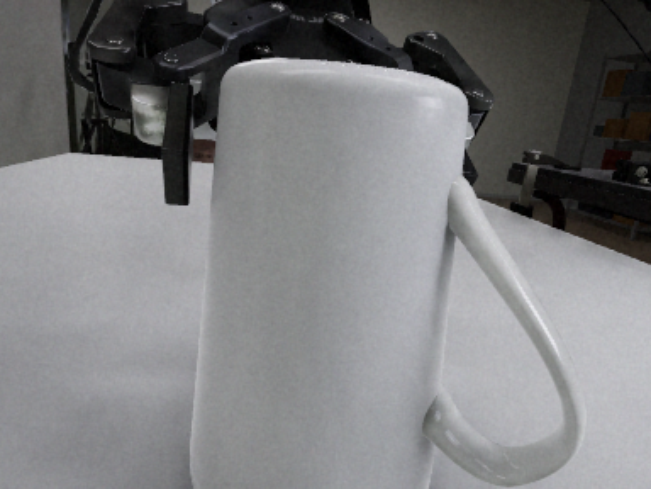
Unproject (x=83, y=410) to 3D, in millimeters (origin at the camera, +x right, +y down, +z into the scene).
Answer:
(-94, 64, 174)

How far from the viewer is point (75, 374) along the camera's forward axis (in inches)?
7.70

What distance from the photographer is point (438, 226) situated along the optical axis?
11.0 centimetres

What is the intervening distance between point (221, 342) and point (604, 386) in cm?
20.3

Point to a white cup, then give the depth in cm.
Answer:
(292, 396), 10.9 cm

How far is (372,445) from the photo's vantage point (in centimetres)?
11.4

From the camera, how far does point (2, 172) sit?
2.123ft

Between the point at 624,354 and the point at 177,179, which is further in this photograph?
the point at 624,354

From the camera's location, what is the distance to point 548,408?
0.646ft

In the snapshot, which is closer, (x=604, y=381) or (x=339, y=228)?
(x=339, y=228)

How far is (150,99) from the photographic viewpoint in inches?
5.46

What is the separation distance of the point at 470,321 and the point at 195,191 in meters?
0.475

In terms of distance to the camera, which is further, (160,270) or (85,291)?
(160,270)

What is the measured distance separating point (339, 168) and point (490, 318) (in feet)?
0.757

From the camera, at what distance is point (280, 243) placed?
103mm

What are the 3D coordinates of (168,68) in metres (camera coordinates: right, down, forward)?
(-0.050, -0.056, 0.142)

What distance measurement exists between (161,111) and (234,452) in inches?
4.03

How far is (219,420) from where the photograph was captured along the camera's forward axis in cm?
12.1
